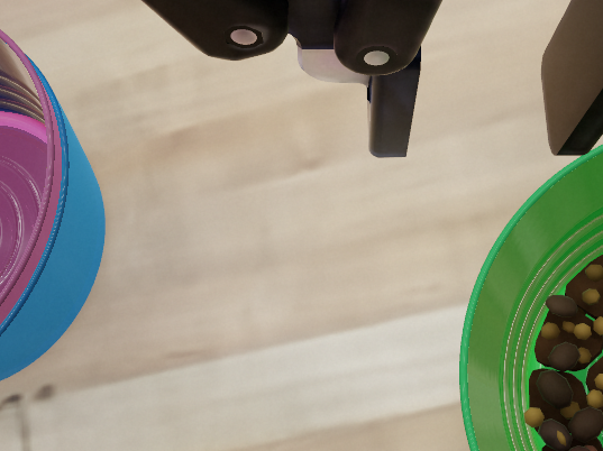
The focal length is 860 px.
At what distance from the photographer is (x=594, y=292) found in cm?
22.3

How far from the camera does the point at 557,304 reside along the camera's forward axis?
8.72 inches

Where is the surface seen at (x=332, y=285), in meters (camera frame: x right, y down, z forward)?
(0.009, 0.018, 0.256)

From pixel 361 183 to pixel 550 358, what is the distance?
80mm

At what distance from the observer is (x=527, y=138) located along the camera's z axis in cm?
25.5

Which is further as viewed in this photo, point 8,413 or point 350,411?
point 8,413

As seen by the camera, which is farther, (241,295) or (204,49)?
(241,295)

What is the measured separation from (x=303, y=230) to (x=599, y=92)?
138 millimetres

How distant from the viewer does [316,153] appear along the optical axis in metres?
0.27

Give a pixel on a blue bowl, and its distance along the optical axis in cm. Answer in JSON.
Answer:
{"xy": [52, 306], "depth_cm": 24.2}

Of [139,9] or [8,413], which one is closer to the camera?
[8,413]

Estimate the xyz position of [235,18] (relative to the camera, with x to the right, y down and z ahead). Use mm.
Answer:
(-9, -27, 111)

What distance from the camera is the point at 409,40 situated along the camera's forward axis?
0.382 feet

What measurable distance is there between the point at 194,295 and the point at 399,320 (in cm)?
6.4

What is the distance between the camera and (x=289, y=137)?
275 mm

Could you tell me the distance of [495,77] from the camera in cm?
26.3

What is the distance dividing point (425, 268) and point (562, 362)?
0.05 meters

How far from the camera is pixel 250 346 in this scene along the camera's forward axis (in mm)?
257
